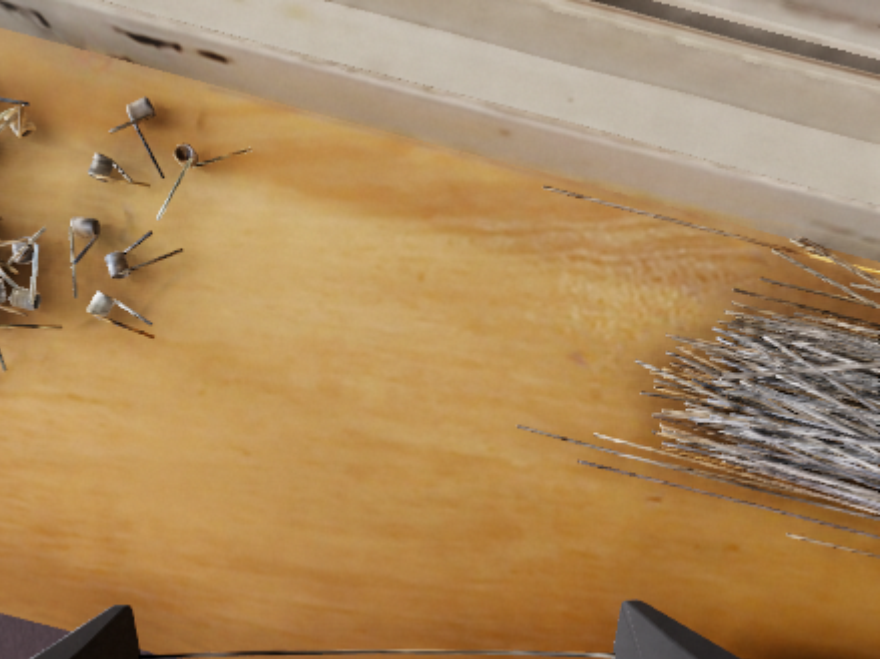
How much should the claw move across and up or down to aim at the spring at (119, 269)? Jog 5.2 cm to the left and 5.0 cm up.
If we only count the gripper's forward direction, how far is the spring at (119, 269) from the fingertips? 4.9 cm ahead.
